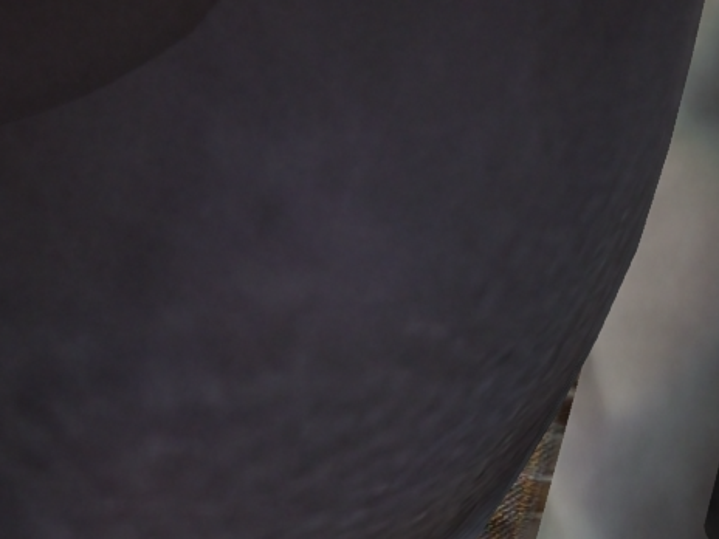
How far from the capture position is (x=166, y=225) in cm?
2.1

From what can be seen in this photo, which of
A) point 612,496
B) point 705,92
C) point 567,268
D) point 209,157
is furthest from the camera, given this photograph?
point 612,496

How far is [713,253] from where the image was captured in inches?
14.28

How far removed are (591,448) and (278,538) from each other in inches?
21.32

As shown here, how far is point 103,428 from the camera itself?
0.086 feet

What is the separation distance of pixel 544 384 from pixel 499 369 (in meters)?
0.015

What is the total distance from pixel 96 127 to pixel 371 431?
0.029m

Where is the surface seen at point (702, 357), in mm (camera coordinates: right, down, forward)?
(175, 45, 365)

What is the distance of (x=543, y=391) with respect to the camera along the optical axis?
65 millimetres

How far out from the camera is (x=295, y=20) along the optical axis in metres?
0.018

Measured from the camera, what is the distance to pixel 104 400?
25 millimetres

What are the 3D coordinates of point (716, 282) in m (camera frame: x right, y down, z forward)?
(0.178, 0.007, 0.356)

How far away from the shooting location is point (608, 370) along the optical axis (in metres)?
0.514

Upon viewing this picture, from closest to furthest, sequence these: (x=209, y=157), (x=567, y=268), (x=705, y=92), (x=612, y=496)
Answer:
1. (x=209, y=157)
2. (x=567, y=268)
3. (x=705, y=92)
4. (x=612, y=496)

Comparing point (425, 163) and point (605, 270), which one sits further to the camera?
point (605, 270)

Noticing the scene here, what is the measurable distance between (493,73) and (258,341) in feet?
0.045

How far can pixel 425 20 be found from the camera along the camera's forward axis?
0.021 meters

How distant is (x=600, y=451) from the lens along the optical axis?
0.516 metres

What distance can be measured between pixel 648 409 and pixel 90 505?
1.475ft

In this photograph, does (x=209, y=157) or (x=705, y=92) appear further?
(x=705, y=92)

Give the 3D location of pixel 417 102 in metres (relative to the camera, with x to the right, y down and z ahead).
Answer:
(0.002, -0.006, 0.023)

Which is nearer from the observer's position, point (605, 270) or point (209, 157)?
point (209, 157)

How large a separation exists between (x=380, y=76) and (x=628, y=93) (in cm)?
2.1
